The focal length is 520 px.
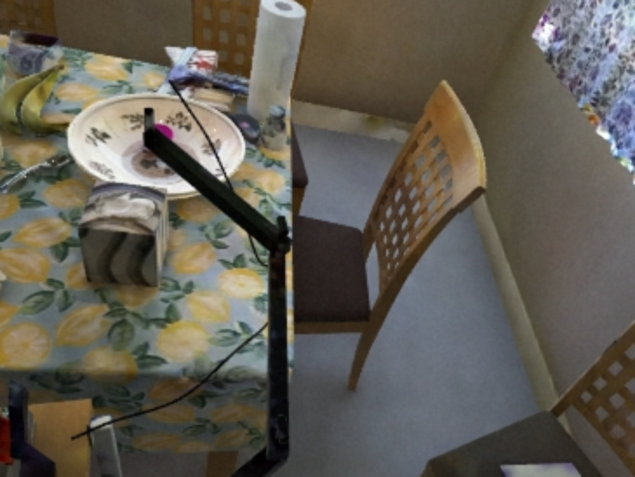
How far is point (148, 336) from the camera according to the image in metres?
0.879

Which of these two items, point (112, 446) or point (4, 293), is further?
point (4, 293)

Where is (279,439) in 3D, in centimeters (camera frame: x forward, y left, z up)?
(47.9, 3.3, -18.4)

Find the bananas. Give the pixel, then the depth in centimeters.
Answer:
(32, 120), 114.4 centimeters

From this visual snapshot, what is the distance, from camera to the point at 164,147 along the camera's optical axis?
726 millimetres

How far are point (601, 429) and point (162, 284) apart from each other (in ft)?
3.485

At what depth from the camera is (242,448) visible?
1.048m

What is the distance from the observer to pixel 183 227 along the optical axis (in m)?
1.059

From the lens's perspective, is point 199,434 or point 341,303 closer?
point 199,434

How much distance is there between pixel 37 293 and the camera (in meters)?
0.902

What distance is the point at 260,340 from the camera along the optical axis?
90.8 centimetres

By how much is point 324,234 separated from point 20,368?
2.919ft

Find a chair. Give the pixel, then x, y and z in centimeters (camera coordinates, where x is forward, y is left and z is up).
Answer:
(465,465), at (111.9, -33.4, -51.3)

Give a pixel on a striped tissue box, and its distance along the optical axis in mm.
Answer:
(110,248), 873 mm

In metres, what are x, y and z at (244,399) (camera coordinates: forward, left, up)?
(0.909, 0.121, -0.277)

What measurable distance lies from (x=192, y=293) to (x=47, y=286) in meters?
0.220

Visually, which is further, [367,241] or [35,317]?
[367,241]

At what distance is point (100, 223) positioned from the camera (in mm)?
854

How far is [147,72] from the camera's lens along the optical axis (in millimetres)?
1406

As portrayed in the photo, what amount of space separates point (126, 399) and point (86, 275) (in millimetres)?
214
